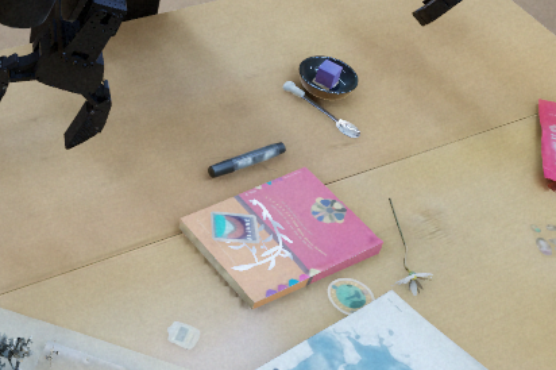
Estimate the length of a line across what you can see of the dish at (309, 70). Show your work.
Actual size: about 9.4 cm
Opposite edges: (298, 68), (356, 87)
Size in pixels = sqrt((356 - 298)^2 + (87 - 68)^2) = 61 px
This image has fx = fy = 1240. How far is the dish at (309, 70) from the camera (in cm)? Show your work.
Distance from the camera = focal length * actual size / size in pixels = 1240 * 9.4 / 61 = 191.1 cm
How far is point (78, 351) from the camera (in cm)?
147.6
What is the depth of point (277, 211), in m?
1.708
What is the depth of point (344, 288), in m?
1.633
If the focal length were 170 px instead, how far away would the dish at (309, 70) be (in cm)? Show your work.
Distance from the camera = focal length * actual size / size in pixels = 170 * 9.4 / 61 = 26.2 cm
